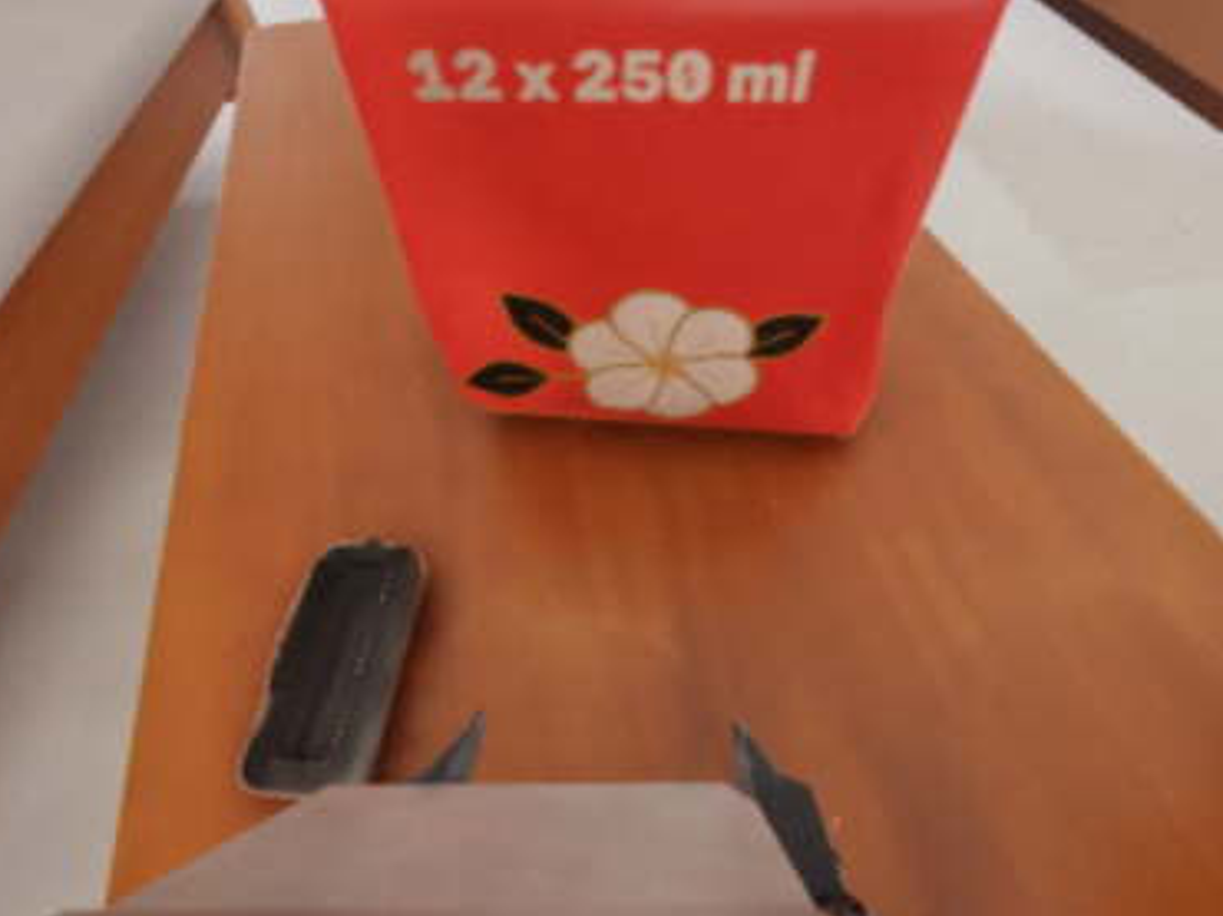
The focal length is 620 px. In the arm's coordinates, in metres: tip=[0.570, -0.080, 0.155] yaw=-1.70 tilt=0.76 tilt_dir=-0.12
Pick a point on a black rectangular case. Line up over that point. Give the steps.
Black rectangular case: at (332, 633)
Spot straight below the gripper: (621, 778)
Offset right in the image ≈ -0.138 m
Offset up in the image ≈ 0.057 m
Image right, in the arm's axes = (cos(yaw), sin(yaw)) = (cos(-1.70), sin(-1.70)) = (-0.129, -0.992)
Image up, in the arm's axes = (-sin(yaw), cos(yaw)) = (0.992, -0.129)
Move = offset right * image right + offset up * image up = -0.138 * (-0.129, -0.992) + 0.057 * (0.992, -0.129) = (0.074, 0.130) m
Goal = tip + move = (0.570, -0.080) + (0.074, 0.130) = (0.644, 0.050) m
Distance to move = sqrt(0.074^2 + 0.130^2) = 0.150 m
Lined up to begin with (within 0.02 m)? 0.150 >= 0.02, so no
